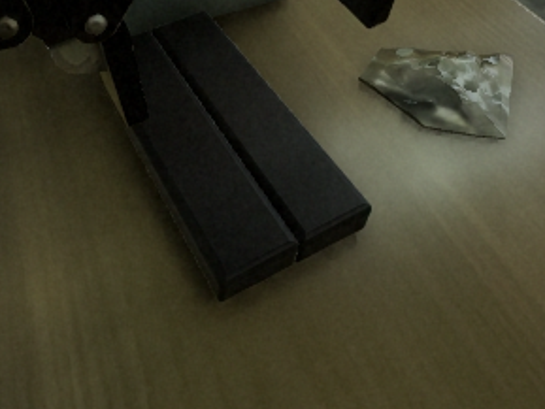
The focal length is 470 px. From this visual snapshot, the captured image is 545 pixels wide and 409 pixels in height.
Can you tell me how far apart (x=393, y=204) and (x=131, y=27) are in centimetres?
16.5

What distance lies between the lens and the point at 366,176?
211mm

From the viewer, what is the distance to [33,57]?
0.796 ft

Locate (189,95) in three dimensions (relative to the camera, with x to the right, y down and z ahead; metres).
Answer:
(-0.039, -0.051, 0.211)

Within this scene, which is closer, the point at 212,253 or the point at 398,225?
the point at 212,253

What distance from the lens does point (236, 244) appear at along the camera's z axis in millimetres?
173

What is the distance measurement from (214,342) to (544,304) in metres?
0.120

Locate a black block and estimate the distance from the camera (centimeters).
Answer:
[238,185], 18.6 centimeters

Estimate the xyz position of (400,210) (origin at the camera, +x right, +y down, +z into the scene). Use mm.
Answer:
(53, 2, 202)

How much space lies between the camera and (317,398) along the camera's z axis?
0.532 ft

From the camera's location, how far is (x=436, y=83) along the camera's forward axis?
228 millimetres

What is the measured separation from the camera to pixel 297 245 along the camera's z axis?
0.575ft

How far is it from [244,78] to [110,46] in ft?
0.373

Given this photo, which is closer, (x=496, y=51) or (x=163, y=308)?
(x=163, y=308)

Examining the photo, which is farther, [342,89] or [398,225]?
[342,89]

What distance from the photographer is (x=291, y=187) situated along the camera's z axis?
7.37 inches

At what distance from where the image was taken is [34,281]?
17.7cm

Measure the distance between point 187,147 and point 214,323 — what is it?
0.072 m
